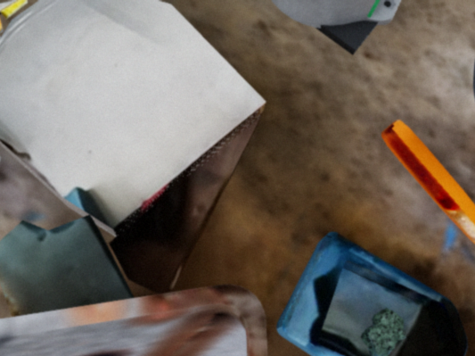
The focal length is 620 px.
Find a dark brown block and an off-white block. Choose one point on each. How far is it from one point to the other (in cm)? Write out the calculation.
Dark brown block: at (151, 237), depth ≈ 58.2 cm
Off-white block: at (130, 101), depth ≈ 59.5 cm
Difference in the image plane ≈ 13.1 cm
Depth difference = 59.5 - 58.2 = 1.3 cm
Distance = sqrt(difference in the image plane^2 + depth difference^2) = sqrt(13.1^2 + 1.3^2) = 13.2 cm
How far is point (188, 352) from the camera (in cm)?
41.5
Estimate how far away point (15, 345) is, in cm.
33.9
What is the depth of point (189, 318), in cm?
35.2
